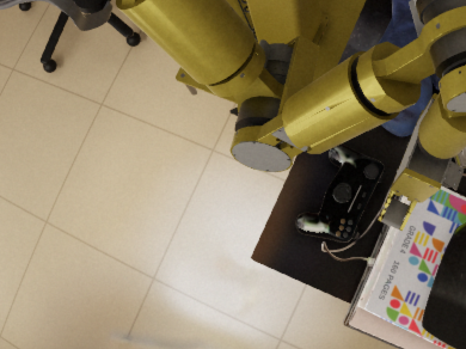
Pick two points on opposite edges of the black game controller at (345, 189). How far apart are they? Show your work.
True size ≈ 15.1 cm
Opposite edges: (323, 237), (362, 153)
Size in the image = √((362 − 323)² + (237 − 153)²) = 93 px
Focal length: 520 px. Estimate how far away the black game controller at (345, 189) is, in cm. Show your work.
Depth = focal length × true size ÷ size in the image = 520 × 15.1 ÷ 93 = 84.4 cm
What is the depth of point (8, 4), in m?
1.068
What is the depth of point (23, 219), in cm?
175.9
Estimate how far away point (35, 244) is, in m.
1.738
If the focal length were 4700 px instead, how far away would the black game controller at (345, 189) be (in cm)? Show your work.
Depth = focal length × true size ÷ size in the image = 4700 × 15.1 ÷ 93 = 763.1 cm
